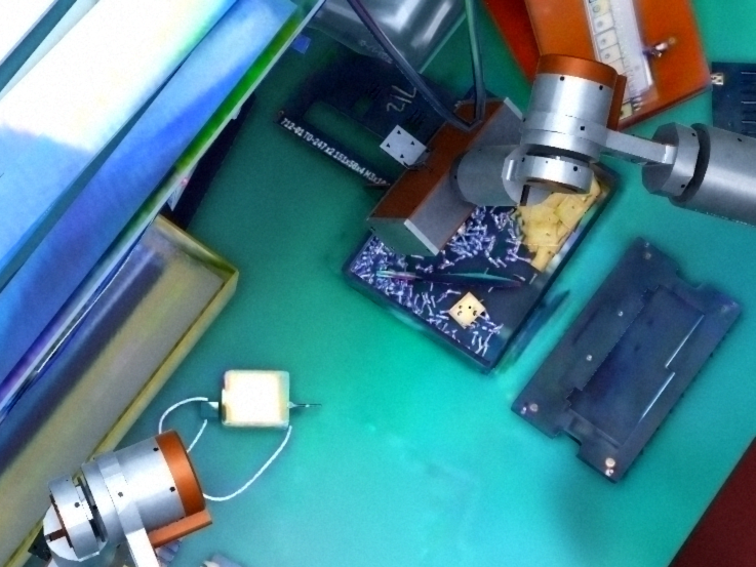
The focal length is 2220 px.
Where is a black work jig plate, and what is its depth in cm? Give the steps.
Position in the image: (678, 321)
Edge pixels: (569, 436), (682, 280)
Apparent span = sqrt((682 - 569)^2 + (436 - 280)^2) = 193 px
True span: about 19.1 cm
Depth = focal length * true span / apparent span = 2220 * 19.1 / 193 = 219.7 cm
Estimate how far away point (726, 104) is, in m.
2.175
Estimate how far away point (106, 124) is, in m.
1.829
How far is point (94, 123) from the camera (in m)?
1.829
